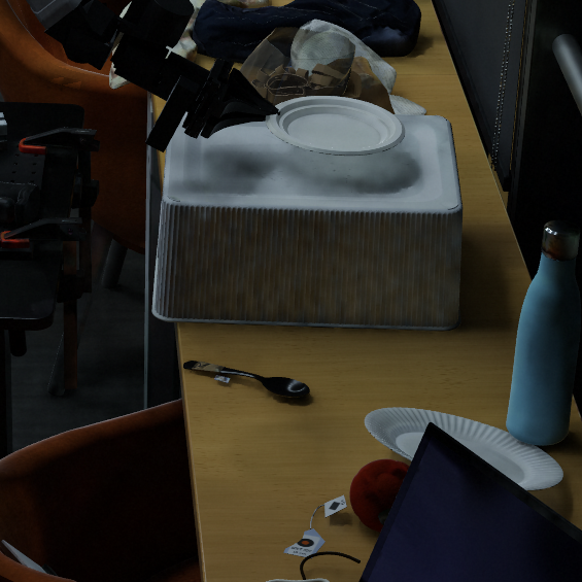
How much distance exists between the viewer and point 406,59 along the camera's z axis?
3.668m

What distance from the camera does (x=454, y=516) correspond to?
2.384m

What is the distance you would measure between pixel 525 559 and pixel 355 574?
0.275 m

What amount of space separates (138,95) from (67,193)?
0.573 m

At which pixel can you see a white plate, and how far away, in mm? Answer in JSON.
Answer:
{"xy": [371, 130], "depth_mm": 3021}

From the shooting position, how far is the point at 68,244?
10.020ft

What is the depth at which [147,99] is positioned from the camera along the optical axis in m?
3.631

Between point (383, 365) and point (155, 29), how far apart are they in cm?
48.4

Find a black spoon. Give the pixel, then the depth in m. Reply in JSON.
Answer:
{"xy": [289, 388], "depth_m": 2.840}

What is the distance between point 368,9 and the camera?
3.709 metres

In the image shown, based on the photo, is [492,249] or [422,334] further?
[492,249]

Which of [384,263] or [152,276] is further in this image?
[152,276]

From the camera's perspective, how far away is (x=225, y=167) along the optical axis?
9.819ft

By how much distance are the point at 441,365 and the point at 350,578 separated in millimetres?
446

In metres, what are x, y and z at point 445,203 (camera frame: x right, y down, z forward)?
(0.185, -0.105, 2.921)

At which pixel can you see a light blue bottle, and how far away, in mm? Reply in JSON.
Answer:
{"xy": [547, 405], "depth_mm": 2729}

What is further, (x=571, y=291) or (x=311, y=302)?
(x=311, y=302)

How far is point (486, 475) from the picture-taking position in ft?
7.740

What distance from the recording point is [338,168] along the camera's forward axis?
300.3 cm

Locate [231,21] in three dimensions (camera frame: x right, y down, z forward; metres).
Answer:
(-0.089, -0.404, 3.646)
